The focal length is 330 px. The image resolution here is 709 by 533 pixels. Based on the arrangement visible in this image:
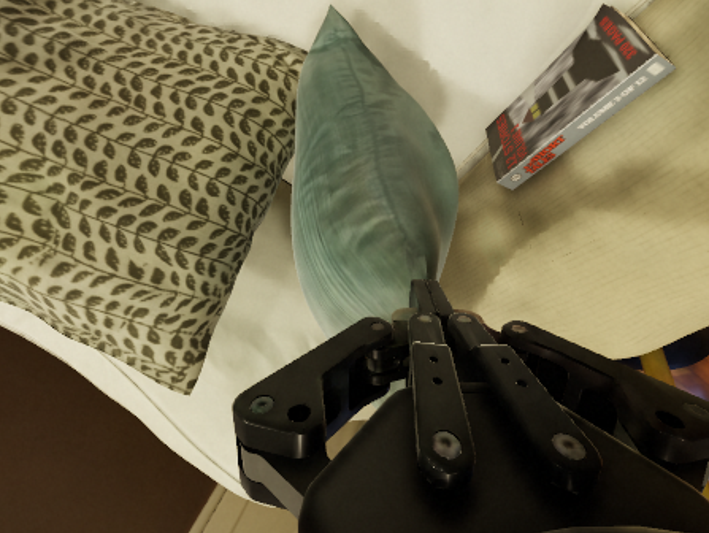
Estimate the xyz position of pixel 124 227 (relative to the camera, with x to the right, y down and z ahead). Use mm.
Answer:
(-233, -43, 345)

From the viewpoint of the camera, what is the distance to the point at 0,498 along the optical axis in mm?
1275

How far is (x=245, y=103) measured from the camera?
0.386m

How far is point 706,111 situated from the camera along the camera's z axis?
0.738 feet

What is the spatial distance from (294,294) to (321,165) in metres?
0.322

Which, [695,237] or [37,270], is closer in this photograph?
[695,237]

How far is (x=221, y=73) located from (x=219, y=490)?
5.600 feet

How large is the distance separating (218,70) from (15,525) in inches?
68.41

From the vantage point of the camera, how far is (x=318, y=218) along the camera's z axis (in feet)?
0.856

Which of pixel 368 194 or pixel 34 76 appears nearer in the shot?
pixel 368 194

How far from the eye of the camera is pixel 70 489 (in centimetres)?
135.6

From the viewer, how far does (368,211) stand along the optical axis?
0.213 meters

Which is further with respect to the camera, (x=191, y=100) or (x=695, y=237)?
(x=191, y=100)

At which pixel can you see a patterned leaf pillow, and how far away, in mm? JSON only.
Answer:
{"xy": [42, 115], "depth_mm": 341}

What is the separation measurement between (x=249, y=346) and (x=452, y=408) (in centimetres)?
50.8

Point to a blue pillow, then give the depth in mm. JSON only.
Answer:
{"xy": [357, 172], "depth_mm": 241}

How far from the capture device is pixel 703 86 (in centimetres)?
22.9

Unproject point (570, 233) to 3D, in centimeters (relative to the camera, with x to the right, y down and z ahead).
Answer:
(21.4, -3.4, 30.8)

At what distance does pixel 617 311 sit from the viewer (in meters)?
0.311

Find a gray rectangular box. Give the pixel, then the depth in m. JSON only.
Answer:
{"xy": [581, 80], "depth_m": 0.305}
